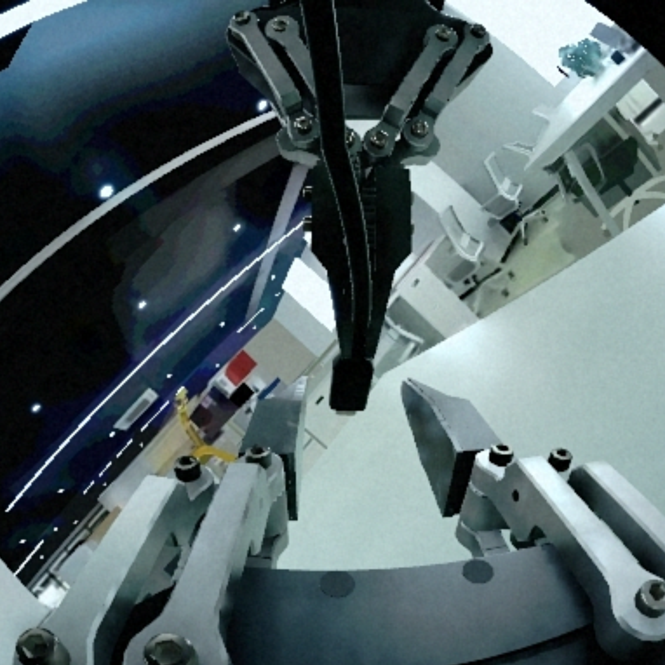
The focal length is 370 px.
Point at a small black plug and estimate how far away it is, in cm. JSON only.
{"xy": [350, 380], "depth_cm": 12.4}
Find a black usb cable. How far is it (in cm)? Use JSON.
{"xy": [335, 145], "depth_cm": 6.9}
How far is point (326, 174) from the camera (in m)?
0.103
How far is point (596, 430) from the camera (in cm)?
19.4
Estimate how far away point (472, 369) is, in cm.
45.9
